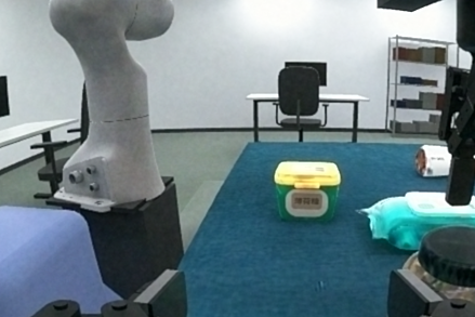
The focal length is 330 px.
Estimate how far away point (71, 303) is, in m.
0.082
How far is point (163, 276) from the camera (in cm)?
11.8
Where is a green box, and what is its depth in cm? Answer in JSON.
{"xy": [312, 182], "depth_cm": 44.1}
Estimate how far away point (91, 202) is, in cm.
49.4
